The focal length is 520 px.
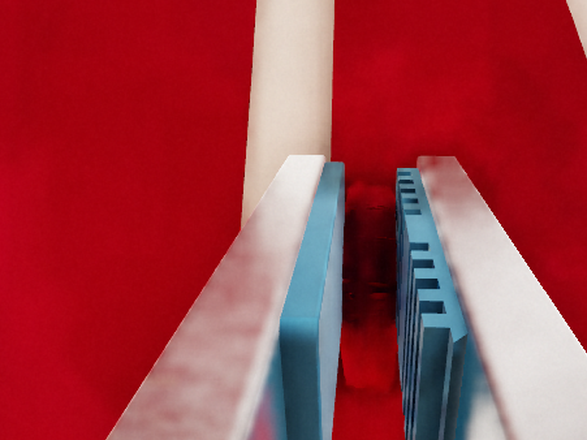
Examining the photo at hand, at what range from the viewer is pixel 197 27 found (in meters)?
0.115

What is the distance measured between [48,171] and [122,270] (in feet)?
0.087

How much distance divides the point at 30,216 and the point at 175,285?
3.4cm

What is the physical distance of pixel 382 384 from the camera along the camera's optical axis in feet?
0.265

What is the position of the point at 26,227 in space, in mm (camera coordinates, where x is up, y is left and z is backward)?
(-2, 55, -114)

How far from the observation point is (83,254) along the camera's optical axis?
4.37 inches

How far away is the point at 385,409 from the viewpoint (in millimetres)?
85

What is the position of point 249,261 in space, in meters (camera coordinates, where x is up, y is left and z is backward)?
(-0.004, 0.004, -0.047)

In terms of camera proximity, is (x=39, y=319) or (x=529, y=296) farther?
(x=39, y=319)

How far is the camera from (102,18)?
11.9 cm

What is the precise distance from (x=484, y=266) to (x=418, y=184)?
28mm

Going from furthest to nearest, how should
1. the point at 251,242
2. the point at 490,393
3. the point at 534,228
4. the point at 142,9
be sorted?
the point at 142,9 → the point at 534,228 → the point at 251,242 → the point at 490,393

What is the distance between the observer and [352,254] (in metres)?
0.075

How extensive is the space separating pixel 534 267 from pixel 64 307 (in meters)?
0.094

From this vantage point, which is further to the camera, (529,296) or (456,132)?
(456,132)

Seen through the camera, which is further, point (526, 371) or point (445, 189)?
point (445, 189)

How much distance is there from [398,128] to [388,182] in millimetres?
12

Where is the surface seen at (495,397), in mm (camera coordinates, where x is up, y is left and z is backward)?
(-11, -12, -29)

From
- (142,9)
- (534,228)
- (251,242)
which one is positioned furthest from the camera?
(142,9)

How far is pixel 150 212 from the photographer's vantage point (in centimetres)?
11.0

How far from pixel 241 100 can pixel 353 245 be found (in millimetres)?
49

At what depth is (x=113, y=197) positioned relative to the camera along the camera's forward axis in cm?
11.2

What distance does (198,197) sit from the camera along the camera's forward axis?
0.109 m
